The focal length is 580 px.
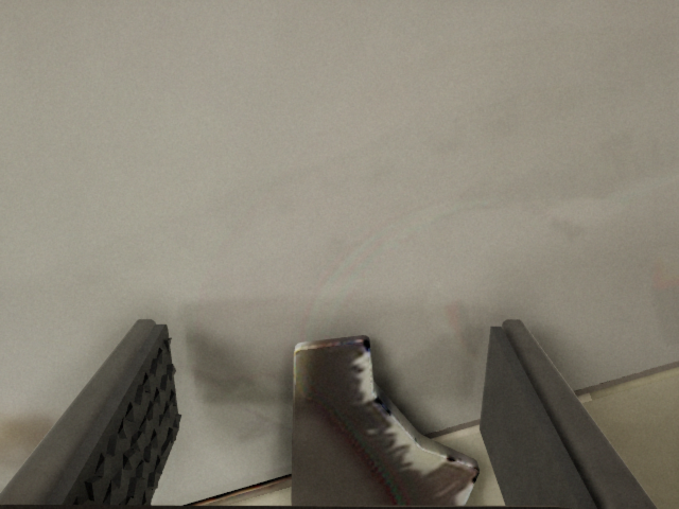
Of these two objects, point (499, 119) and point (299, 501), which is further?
point (299, 501)

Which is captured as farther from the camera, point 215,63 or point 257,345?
point 257,345

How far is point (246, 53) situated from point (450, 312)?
0.207 ft

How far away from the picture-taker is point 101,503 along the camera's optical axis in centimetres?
8.1

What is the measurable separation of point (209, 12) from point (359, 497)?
0.105 m

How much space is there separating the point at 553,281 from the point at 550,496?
0.156 ft

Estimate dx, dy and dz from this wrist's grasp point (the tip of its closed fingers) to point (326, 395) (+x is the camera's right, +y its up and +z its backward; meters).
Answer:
(-0.001, -0.005, -0.006)

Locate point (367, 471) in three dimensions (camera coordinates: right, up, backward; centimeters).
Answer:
(0.6, -4.8, -12.8)

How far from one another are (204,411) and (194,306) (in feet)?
0.090

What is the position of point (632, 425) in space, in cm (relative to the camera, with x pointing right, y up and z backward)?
(6.6, -3.8, -13.0)

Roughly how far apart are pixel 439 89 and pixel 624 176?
3.8 centimetres

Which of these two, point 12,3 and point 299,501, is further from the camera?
point 299,501

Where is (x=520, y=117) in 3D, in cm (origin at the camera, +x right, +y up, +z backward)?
(3.2, 2.4, -10.1)

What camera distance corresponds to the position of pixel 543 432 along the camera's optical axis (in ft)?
0.269

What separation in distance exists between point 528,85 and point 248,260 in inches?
2.37

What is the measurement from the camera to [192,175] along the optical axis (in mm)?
106

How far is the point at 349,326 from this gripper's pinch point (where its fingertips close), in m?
0.011

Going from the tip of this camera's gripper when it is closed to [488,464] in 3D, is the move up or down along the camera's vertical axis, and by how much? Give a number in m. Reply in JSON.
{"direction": "down", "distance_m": 0.025}

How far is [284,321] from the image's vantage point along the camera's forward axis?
120 millimetres

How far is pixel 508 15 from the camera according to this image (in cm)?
9.4

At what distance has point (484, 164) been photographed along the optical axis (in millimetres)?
105

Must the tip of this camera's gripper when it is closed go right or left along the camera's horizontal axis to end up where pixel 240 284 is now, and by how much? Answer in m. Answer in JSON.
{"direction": "left", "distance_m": 0.018}

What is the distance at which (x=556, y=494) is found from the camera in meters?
0.077

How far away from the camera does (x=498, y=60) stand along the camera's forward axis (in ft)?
0.319

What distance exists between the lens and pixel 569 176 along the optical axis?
106mm
